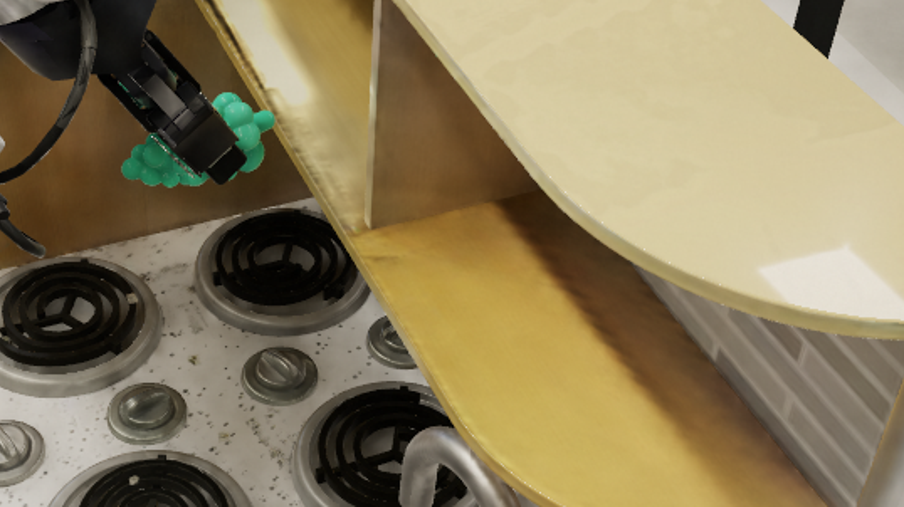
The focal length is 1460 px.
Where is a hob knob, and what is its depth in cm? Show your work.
Location: (153, 410)
Opposite edges: (119, 407), (171, 407)
Size in pixels = 171 - 119 = 52 px
True size ≈ 3.4 cm
Depth = focal length × true size / size in pixels = 1460 × 3.4 / 52 = 95.5 cm
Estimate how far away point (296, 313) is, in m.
1.071
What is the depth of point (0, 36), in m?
0.650
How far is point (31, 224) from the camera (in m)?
1.076
